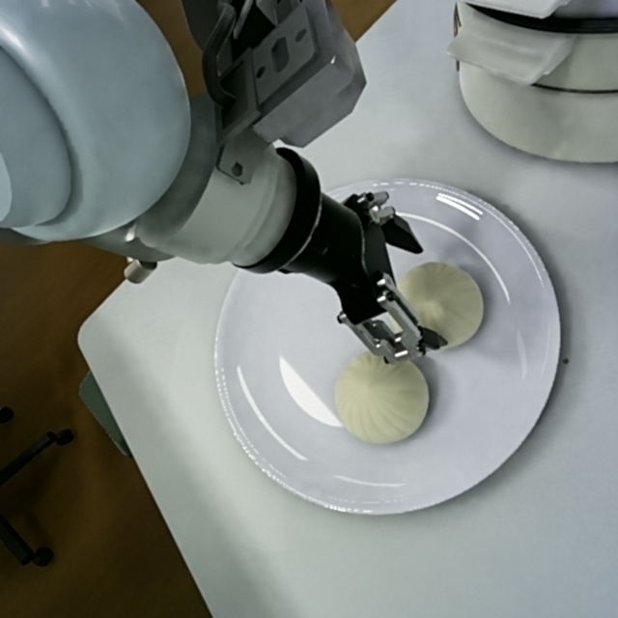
which one is more distant the spot at 348,210 or the steamed baozi seen at 378,413 The steamed baozi seen at 378,413.
How far away does the spot at 107,100 sit from the point where this was shot? A rough figure will do. 13 cm.
What's the range from the camera to the spot at 88,146? A rough figure will do. 13 cm.
depth check: the spot at 298,231 vs the spot at 331,405, which is farther The spot at 331,405.
the spot at 364,117 further than 30 cm from cam
Return a boolean. True
Give me the direct distance from the steamed baozi seen at 378,413 to the spot at 88,146. A rough figure will do. 26 cm.
what depth is the spot at 281,491 at
A rough figure will do. 38 cm.
